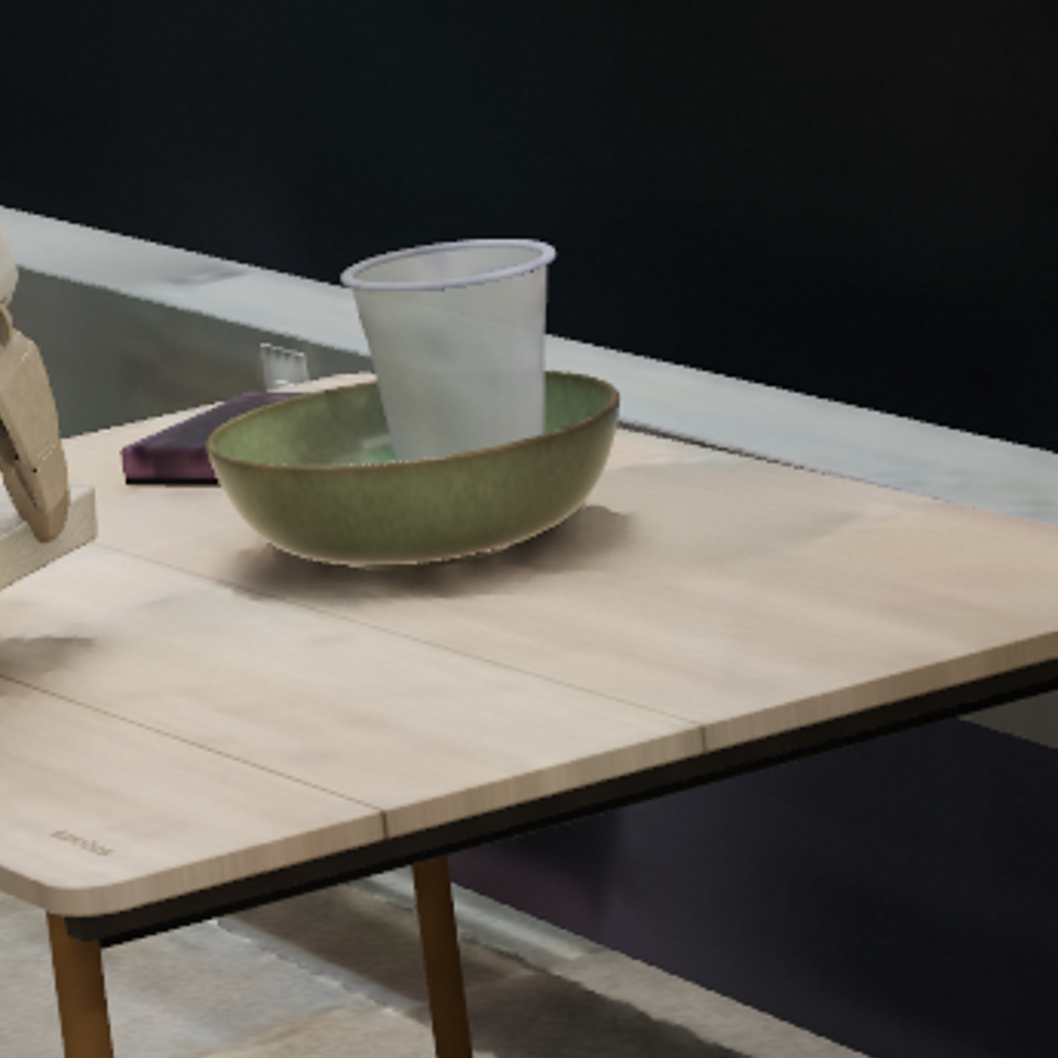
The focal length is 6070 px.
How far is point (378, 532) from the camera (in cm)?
286.5
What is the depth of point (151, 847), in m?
2.497
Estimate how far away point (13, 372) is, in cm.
276.5
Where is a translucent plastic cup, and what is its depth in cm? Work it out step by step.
Pixel: (424, 305)
Endpoints: (371, 363), (545, 328)
Apparent size = √((545 − 371)² + (363 − 328)²) = 177 px
Physical size ≈ 8.4 cm
Distance from the camera = focal length × physical size ÷ apparent size = 6070 × 8.4 ÷ 177 = 288.1 cm
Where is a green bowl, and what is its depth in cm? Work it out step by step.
Pixel: (452, 507)
Endpoints: (221, 484), (606, 464)
Apparent size = √((606 − 221)² + (484 − 464)²) = 386 px
Physical size ≈ 18.4 cm
Distance from the camera = focal length × physical size ÷ apparent size = 6070 × 18.4 ÷ 386 = 289.3 cm
